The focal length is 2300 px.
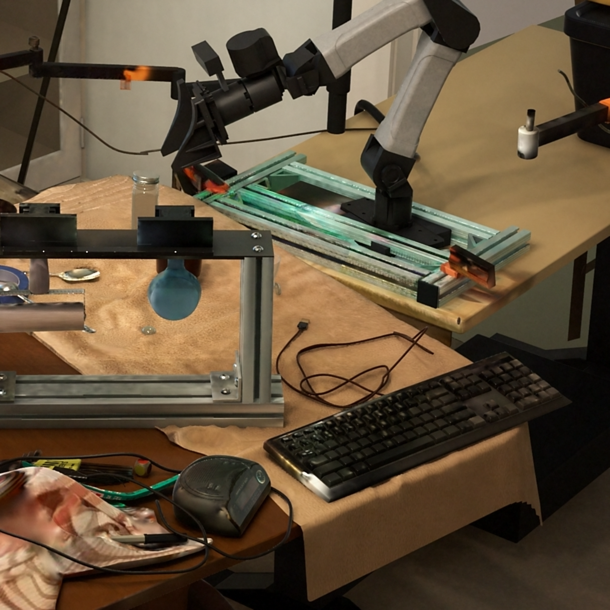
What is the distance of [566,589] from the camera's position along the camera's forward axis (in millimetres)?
4207

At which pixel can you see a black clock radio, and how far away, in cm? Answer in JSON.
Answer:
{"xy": [227, 478], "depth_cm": 295.9}

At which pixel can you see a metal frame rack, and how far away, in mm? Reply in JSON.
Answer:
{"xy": [170, 405], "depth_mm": 3141}

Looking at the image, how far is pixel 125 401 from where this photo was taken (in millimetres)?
3141

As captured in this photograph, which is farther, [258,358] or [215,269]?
[215,269]

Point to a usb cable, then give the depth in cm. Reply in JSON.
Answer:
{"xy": [422, 330], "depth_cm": 330.3}

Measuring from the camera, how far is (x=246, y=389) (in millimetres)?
3139

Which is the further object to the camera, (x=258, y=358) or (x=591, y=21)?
(x=591, y=21)

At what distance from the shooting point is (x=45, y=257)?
3.021 meters

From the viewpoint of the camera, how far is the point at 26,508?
284.0 cm

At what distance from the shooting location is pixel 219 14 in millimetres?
5052

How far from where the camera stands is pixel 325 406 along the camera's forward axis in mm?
3230

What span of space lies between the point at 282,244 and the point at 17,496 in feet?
3.362

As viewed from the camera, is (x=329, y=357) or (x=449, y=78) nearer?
(x=329, y=357)

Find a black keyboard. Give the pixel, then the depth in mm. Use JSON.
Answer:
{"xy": [403, 430], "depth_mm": 3149}

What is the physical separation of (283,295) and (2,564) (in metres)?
0.871

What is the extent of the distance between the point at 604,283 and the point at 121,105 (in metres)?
1.297

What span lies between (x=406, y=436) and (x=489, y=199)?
937mm

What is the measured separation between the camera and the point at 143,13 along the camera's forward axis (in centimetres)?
522.8

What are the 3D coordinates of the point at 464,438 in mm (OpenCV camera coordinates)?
(219, 184, 3161)

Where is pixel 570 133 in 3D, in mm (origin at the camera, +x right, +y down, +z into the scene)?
(362, -235, 3142)
